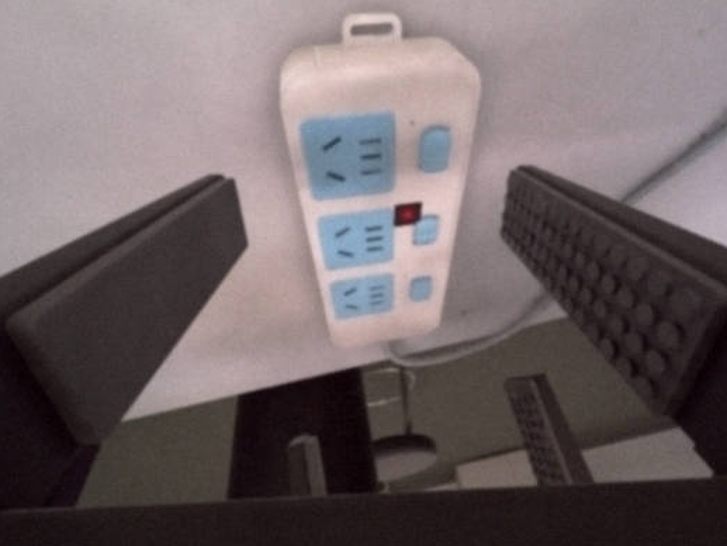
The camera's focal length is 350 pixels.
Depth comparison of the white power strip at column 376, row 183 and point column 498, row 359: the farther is point column 498, row 359.
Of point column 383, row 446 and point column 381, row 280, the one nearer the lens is point column 381, row 280.
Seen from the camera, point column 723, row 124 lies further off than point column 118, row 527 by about 5.8in.
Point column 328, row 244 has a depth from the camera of 6.2in.
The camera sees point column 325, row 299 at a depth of 7.4in.
